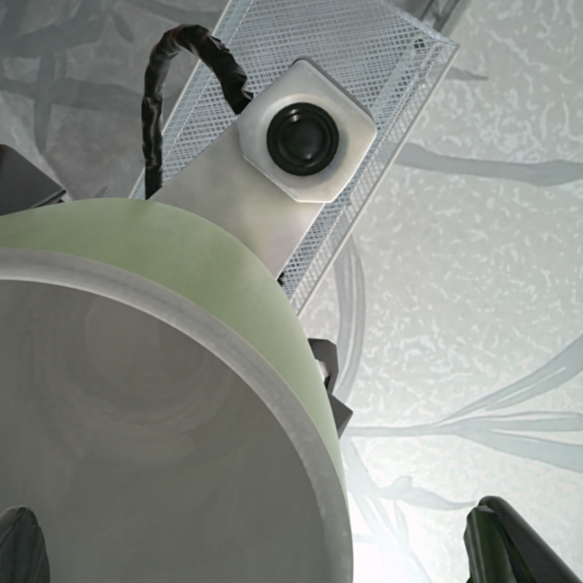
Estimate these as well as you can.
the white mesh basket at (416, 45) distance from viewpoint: 27 inches
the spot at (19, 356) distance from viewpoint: 7 inches
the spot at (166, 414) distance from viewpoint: 7 inches
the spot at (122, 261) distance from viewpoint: 3 inches
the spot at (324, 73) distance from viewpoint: 9 inches
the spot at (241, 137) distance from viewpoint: 8 inches
